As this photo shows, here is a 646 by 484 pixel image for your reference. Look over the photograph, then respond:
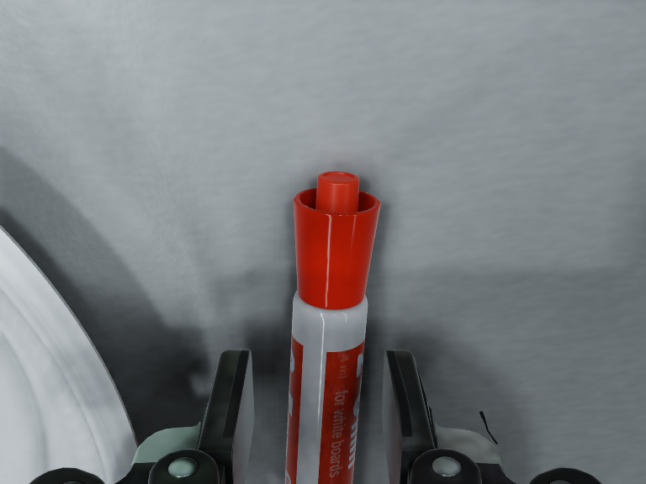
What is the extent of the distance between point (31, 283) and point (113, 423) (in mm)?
35

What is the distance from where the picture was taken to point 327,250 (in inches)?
5.56

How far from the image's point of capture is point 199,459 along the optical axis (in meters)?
0.119

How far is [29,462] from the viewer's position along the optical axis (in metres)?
0.183

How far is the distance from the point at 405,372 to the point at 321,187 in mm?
45

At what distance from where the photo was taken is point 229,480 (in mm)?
128

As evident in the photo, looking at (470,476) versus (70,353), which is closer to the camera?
(470,476)

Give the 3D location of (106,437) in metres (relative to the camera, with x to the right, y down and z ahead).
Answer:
(-0.046, 0.042, 0.144)

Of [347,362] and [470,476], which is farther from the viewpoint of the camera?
[347,362]

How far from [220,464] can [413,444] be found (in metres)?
0.036

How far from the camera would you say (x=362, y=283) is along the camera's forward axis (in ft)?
0.487

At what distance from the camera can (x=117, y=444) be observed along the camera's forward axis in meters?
0.145

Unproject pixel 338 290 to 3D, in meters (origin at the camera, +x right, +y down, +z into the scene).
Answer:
(0.003, 0.010, 0.145)

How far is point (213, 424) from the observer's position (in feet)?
0.432

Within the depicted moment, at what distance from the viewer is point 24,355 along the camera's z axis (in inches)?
5.96
